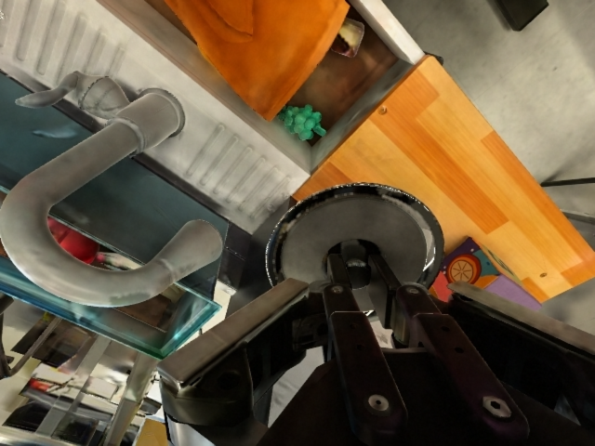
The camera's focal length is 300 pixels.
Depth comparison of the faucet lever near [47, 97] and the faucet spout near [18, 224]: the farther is the faucet lever.
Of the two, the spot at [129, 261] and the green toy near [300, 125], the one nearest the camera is the spot at [129, 261].
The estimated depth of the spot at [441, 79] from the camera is 29 cm.
